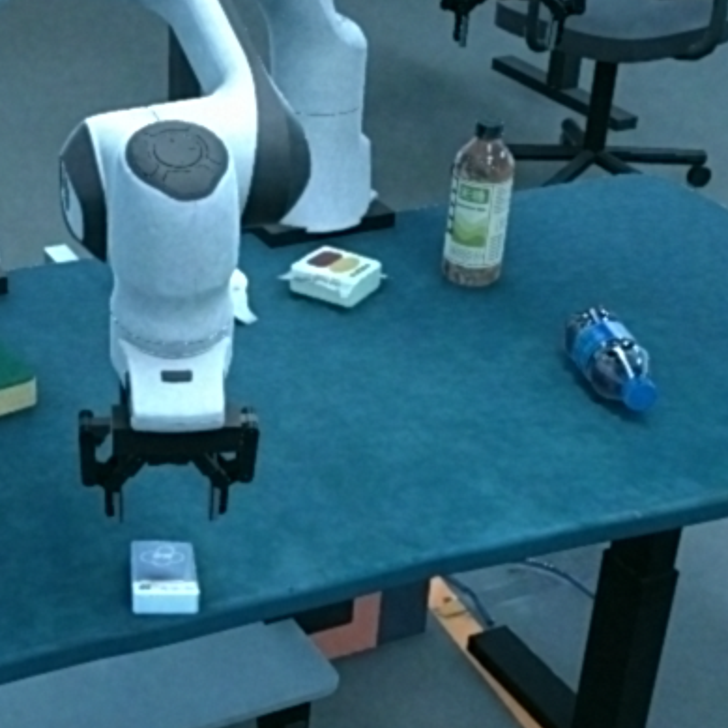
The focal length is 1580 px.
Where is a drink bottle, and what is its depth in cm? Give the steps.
Pixel: (466, 249)
Edges: (469, 286), (487, 140)
Size in the image = √((487 - 469)² + (286 - 140)²) = 147 px
True size ≈ 16.8 cm
Depth = focal length × true size / size in the image = 1580 × 16.8 / 147 = 180.6 cm
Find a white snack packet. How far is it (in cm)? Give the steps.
Pixel: (317, 272)
Edges: (294, 263), (376, 288)
Size in the image = √((376 - 294)² + (288 - 263)²) = 86 px
True size ≈ 9.7 cm
Depth = focal length × true size / size in the image = 1580 × 9.7 / 86 = 178.2 cm
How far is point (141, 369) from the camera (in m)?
1.09
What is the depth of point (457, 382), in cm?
160.1
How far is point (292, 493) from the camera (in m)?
1.42
